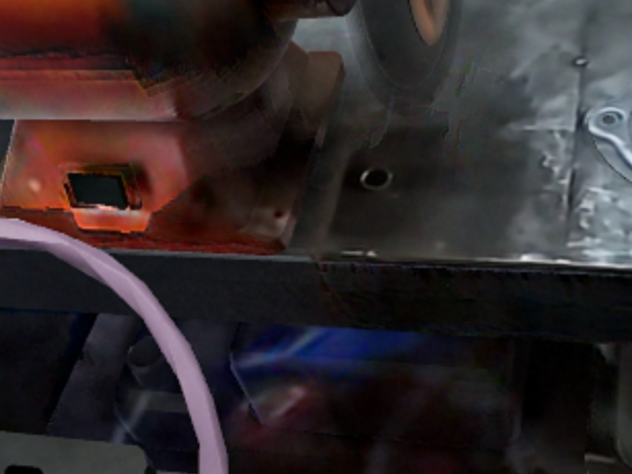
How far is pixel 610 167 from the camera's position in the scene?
0.426 metres

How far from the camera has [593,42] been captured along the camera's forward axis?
0.479 m

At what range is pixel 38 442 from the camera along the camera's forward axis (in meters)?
0.366

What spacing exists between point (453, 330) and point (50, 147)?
0.643ft

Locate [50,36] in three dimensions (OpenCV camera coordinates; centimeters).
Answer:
(-9.1, -6.9, 35.1)

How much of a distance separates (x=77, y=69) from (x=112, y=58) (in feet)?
0.055

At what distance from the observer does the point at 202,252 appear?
1.479 feet

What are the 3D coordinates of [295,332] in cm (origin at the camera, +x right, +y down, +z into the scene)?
(-1.5, 7.4, 78.8)

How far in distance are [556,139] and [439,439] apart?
1.352 feet

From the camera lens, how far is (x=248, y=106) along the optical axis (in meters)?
0.452

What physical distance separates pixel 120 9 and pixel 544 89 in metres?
0.217

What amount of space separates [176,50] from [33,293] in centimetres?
21.2

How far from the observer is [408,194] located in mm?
445

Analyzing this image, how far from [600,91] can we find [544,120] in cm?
3.1

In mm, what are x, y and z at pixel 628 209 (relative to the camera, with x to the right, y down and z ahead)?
(131, -11, 410)

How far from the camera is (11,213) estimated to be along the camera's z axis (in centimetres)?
47.1

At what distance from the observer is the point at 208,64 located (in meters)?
0.362

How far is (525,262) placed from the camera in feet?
1.331
